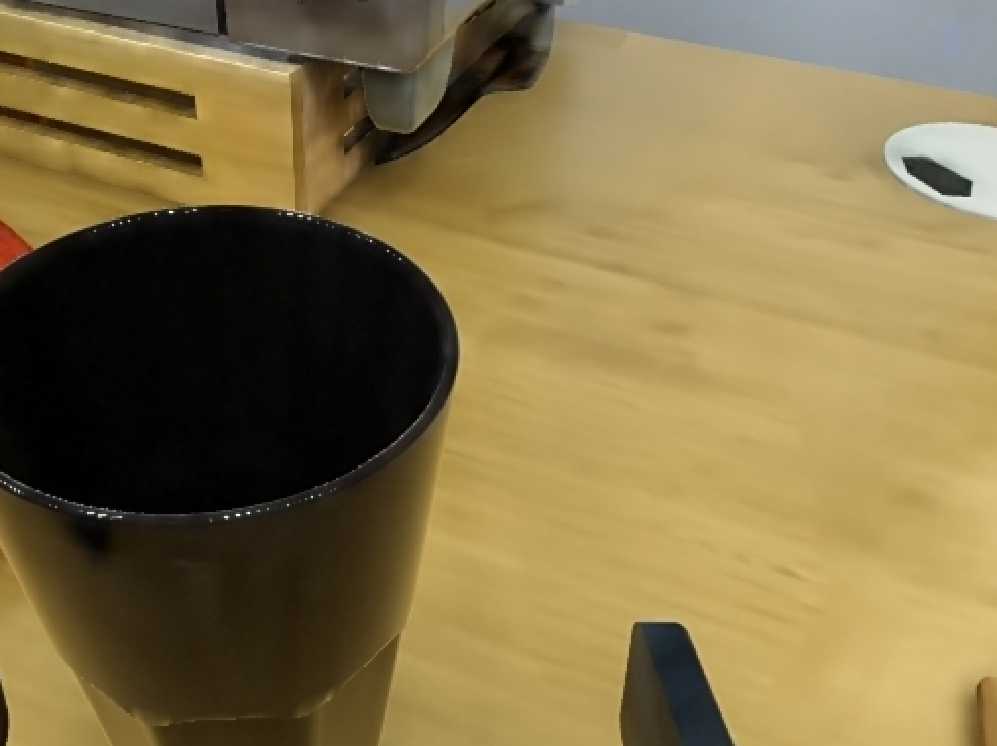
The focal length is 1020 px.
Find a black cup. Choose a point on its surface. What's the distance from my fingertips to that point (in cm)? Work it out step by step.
Where the fingertips would meet: pixel (317, 618), depth ≈ 15.2 cm
Black cup: pixel (220, 637), depth ≈ 14.4 cm
Forward = object depth - fingertip depth = 14.4 - 15.2 = -0.8 cm
Right of the fingertips ≈ -1.3 cm
Down from the fingertips ≈ 0.2 cm
Straight-line distance = sqrt(forward^2 + right^2 + down^2) = sqrt((-0.8)^2 + (-1.3)^2 + 0.2^2) = 1.5 cm
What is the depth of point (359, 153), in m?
0.447
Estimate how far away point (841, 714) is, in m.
0.259
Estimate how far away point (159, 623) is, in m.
0.142
